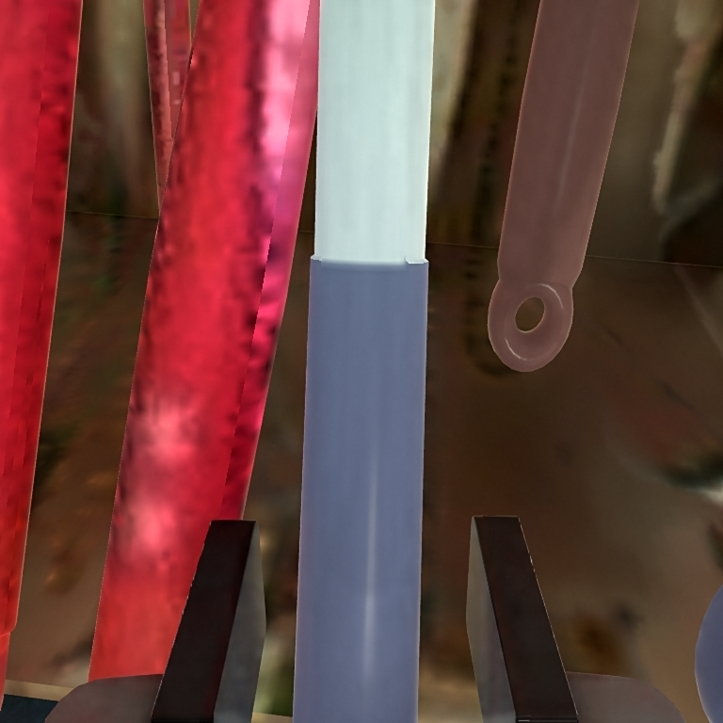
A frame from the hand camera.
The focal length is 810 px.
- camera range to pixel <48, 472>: 20.6 centimetres
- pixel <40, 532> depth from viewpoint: 18.5 centimetres
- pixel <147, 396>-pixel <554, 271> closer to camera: pixel <147, 396>
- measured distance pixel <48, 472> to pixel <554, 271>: 13.6 centimetres
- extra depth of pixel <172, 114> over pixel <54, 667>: 10.3 centimetres
